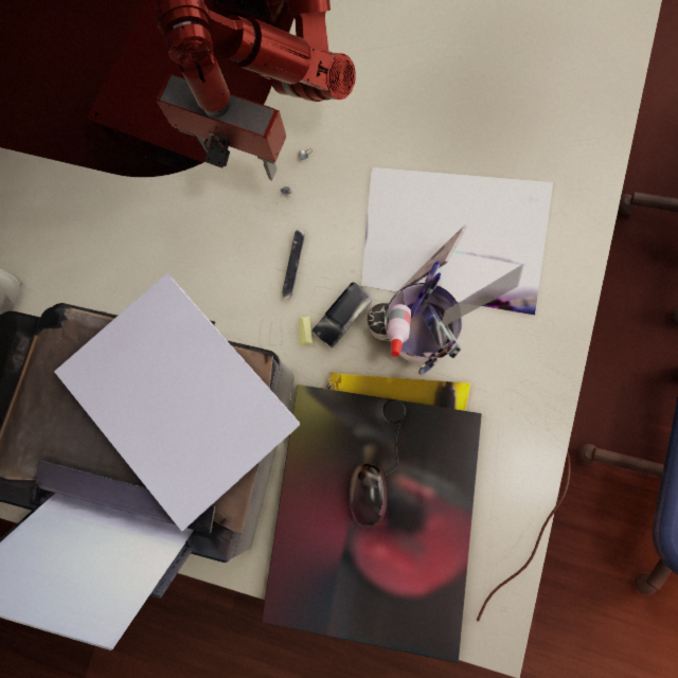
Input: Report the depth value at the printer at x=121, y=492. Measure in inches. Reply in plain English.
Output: Along the camera's viewing axis, the printer at x=121, y=492 is 38.8 inches out.
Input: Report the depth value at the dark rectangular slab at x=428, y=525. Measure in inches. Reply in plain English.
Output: Along the camera's viewing axis, the dark rectangular slab at x=428, y=525 is 42.7 inches out.
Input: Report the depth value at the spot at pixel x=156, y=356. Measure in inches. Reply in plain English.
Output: Along the camera's viewing axis, the spot at pixel x=156, y=356 is 39.8 inches out.
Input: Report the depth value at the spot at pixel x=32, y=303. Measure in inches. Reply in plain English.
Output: Along the camera's viewing axis, the spot at pixel x=32, y=303 is 48.7 inches out.
